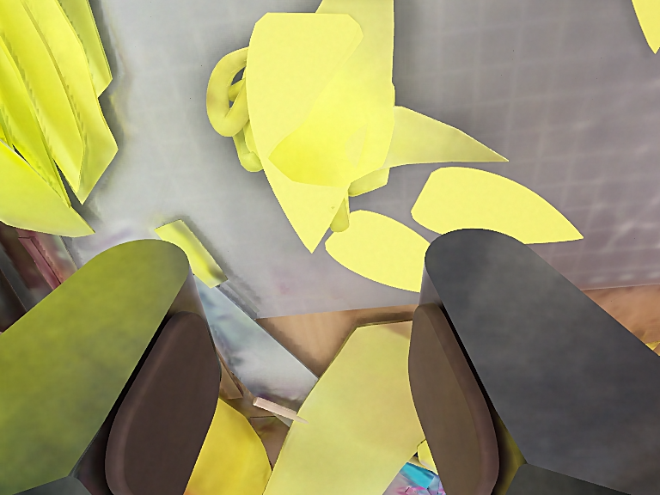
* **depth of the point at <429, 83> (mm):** 129
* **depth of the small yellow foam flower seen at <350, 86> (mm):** 97
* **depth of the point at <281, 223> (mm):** 159
